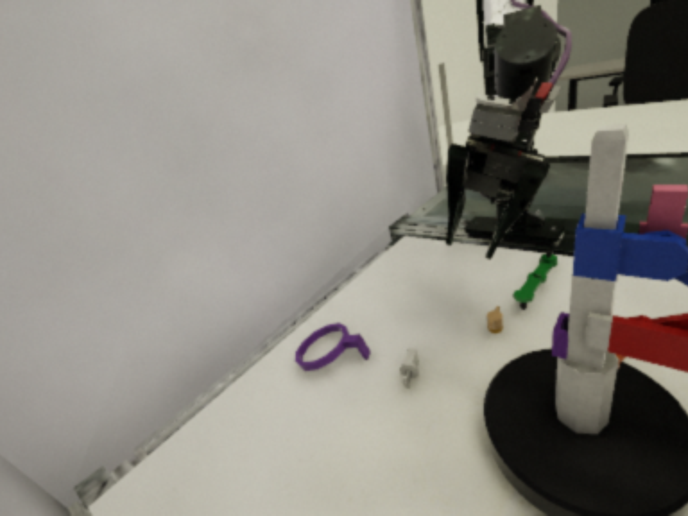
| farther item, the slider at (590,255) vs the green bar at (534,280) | the green bar |
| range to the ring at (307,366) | 52.5cm |
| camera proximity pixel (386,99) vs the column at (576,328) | the column at (576,328) |
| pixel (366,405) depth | 45.7cm |
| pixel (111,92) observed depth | 47.6cm |
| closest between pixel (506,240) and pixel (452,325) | pixel (452,325) |
